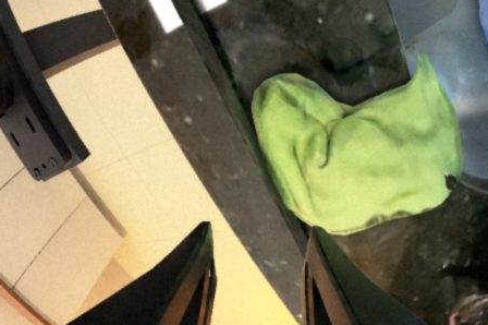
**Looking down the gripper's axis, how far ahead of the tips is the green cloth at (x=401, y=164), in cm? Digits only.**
7.9

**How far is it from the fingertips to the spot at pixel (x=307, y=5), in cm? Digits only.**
12.0

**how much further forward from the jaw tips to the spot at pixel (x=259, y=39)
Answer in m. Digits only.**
0.098

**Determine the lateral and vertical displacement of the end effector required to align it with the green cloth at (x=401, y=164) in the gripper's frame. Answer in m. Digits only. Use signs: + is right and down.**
0.089, 0.016

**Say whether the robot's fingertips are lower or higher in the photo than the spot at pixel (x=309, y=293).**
higher

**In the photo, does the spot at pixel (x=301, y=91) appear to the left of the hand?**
no

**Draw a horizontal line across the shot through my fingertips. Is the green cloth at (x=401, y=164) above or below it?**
above

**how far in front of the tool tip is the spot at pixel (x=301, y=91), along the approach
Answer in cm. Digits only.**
9.1

